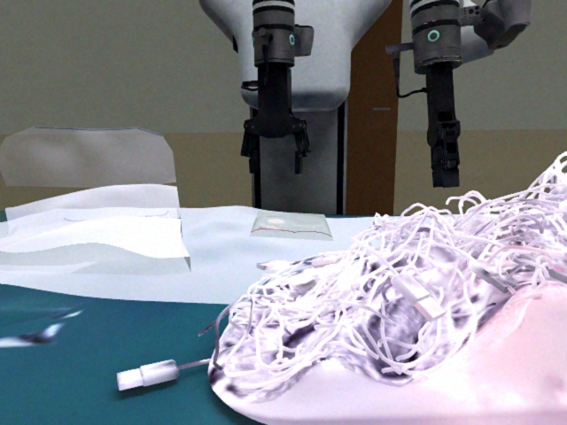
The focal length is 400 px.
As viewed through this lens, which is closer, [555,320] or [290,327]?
[555,320]

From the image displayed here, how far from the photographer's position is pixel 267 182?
37.12 inches

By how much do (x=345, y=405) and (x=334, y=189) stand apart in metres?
0.757

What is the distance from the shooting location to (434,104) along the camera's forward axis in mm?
483

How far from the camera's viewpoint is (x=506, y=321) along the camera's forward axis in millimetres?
208

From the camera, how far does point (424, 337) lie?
24.3 centimetres

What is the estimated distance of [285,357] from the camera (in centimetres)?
24.7

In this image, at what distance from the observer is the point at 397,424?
186mm

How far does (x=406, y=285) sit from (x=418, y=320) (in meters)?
0.037

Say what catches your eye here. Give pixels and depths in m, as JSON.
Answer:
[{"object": "translucent bag", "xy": [121, 158], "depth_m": 0.577}, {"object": "filled zip bag", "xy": [267, 220], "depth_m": 0.594}]

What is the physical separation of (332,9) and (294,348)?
0.624 meters

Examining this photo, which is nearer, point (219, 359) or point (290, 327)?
point (219, 359)

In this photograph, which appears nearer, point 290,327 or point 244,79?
point 290,327

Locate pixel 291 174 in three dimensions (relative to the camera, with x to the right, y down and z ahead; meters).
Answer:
(0.018, -0.088, 0.934)

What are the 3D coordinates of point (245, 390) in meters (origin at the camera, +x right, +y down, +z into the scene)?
(-0.021, 0.101, 0.224)

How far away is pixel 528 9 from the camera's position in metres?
0.445

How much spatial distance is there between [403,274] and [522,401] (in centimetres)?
8.7

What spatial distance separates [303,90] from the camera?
0.721 meters
